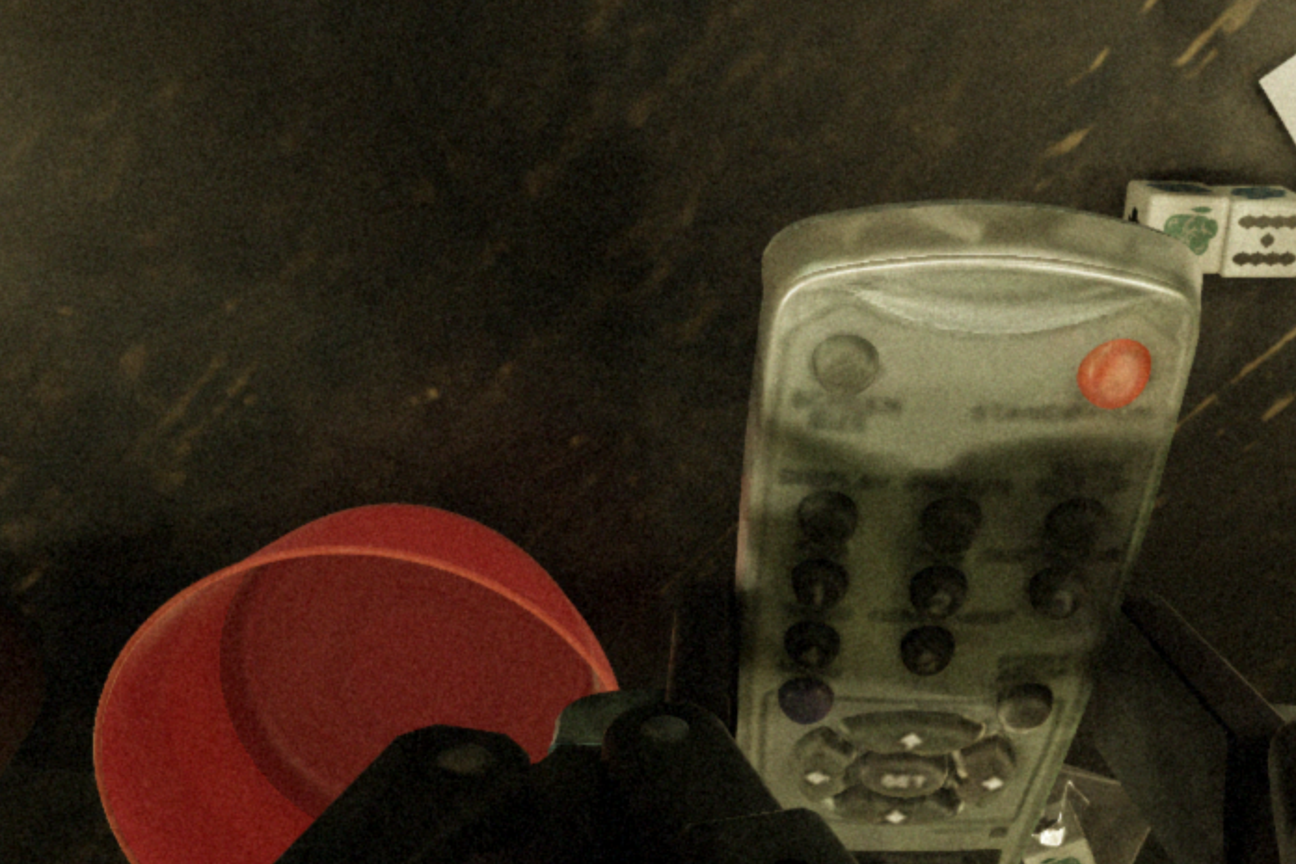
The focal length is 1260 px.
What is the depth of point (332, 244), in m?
0.277
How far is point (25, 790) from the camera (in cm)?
33.5
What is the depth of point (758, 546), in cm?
14.8
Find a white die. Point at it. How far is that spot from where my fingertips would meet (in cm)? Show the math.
Where the fingertips would meet: pixel (910, 645), depth ≈ 16.8 cm
White die: pixel (1250, 243), depth ≈ 25.2 cm
Ahead = object depth - fingertip depth = 25.2 - 16.8 = 8.4 cm
Right of the fingertips ≈ 8.4 cm
Down from the fingertips ≈ -6.2 cm
Distance = sqrt(ahead^2 + right^2 + down^2) = sqrt(8.4^2 + 8.4^2 + (-6.2)^2) = 13.4 cm
